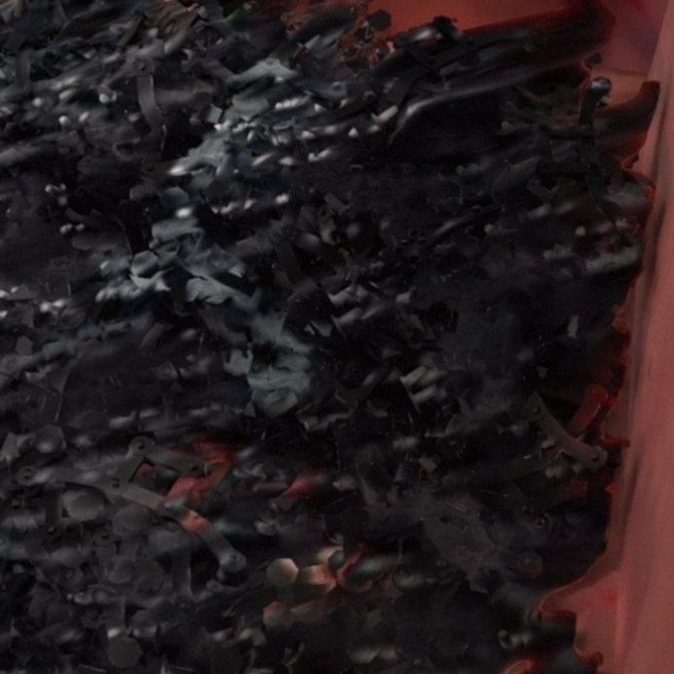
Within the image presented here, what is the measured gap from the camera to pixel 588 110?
2.175 feet

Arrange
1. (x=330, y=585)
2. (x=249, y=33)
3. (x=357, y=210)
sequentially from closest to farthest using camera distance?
(x=330, y=585) → (x=357, y=210) → (x=249, y=33)

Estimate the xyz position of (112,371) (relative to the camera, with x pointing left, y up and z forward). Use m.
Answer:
(0.104, -0.016, 0.624)

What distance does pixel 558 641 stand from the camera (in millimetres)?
570

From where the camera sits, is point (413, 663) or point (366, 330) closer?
point (413, 663)

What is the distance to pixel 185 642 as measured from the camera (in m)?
0.54

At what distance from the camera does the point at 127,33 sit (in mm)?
718

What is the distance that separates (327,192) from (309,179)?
1.1 cm

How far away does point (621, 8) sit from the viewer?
0.78 m

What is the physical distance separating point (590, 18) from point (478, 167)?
158mm

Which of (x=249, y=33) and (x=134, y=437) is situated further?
(x=249, y=33)

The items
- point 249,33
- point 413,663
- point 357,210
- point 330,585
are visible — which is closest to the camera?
point 413,663

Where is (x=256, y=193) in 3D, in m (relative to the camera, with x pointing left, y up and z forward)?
(0.039, 0.069, 0.640)

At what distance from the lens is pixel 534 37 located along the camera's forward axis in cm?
68.3

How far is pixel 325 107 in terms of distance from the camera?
2.158ft

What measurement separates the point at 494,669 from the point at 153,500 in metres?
0.16

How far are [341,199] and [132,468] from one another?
165mm

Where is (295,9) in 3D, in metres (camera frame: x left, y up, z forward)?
(0.023, 0.178, 0.724)

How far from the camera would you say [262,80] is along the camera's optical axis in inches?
26.31

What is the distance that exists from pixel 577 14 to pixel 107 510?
39.7 cm

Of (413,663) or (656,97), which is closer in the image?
(413,663)

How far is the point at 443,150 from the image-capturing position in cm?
66.0

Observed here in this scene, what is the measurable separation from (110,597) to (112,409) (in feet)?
0.32
